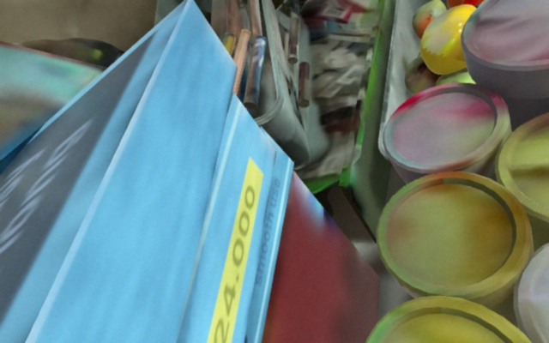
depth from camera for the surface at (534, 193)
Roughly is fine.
About 4in.
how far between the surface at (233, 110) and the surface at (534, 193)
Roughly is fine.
About 3in.
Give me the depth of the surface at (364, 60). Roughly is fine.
About 13in.
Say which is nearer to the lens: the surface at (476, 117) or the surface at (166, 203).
The surface at (166, 203).
